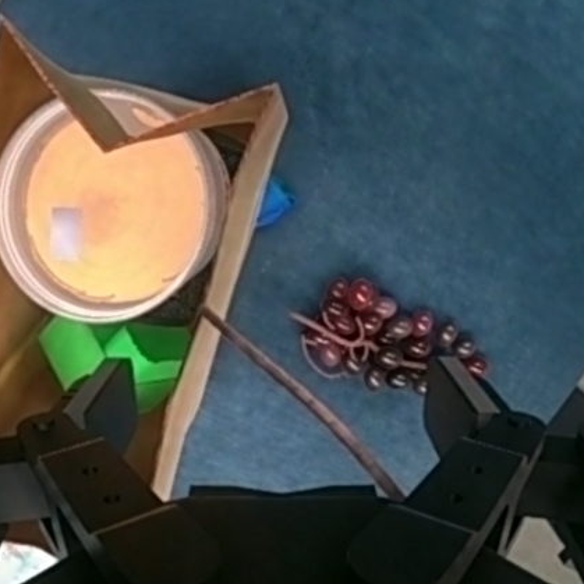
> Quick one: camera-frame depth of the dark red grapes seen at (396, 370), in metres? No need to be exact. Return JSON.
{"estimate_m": 0.42}
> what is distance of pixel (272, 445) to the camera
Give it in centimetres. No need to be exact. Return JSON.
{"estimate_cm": 47}
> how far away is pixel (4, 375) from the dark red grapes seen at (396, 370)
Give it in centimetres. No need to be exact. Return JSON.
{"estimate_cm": 28}
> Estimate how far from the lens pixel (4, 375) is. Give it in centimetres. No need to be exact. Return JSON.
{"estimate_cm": 28}
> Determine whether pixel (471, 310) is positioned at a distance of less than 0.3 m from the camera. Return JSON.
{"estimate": false}
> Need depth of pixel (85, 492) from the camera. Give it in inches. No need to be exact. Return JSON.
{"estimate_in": 3}
